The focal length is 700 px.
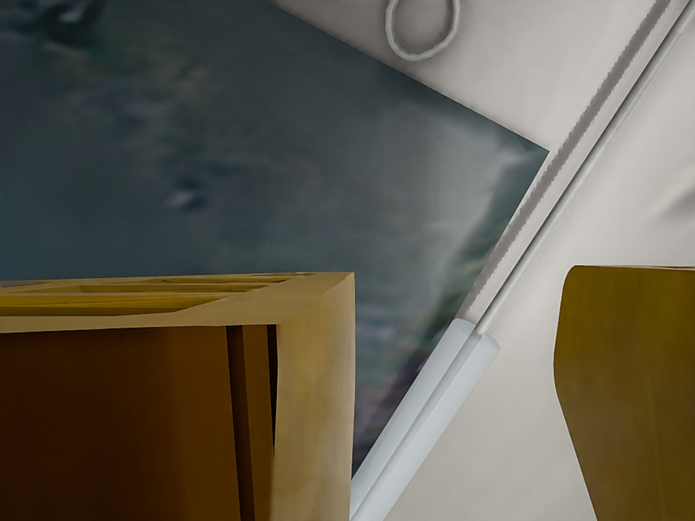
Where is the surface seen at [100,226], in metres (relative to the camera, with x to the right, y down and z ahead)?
(-0.044, -0.006, 0.125)

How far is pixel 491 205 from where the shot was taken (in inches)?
4.98

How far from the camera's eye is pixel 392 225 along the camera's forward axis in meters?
0.13

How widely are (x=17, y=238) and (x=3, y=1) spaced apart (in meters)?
0.04

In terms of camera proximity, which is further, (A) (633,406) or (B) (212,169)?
(B) (212,169)

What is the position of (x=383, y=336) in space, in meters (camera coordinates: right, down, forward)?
(0.007, 0.015, 0.135)

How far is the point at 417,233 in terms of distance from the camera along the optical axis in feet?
0.42

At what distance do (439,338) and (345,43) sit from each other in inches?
2.29

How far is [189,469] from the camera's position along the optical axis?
0.082ft

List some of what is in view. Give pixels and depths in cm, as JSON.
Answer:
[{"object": "brush", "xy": [467, 356], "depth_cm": 12.7}]

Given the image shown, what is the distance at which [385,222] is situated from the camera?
127mm

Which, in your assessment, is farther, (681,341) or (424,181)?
(424,181)

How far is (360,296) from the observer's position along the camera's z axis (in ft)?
0.43

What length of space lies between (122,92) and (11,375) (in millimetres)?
104

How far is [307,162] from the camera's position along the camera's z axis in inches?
4.81

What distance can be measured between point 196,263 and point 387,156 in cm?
4.0

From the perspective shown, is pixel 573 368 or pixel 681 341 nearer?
pixel 681 341

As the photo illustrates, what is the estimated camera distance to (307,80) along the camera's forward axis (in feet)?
0.38
